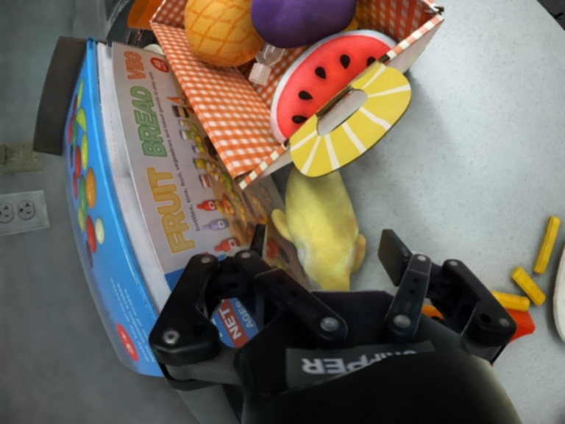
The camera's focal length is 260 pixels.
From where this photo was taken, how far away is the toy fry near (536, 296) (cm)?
approximately 14.3 centimetres
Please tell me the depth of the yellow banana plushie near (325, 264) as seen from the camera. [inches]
approximately 7.7 inches
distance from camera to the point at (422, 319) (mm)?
approximately 83 millimetres
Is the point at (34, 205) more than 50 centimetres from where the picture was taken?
no
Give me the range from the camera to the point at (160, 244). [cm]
approximately 14.4 centimetres
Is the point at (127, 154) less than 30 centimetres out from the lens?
yes
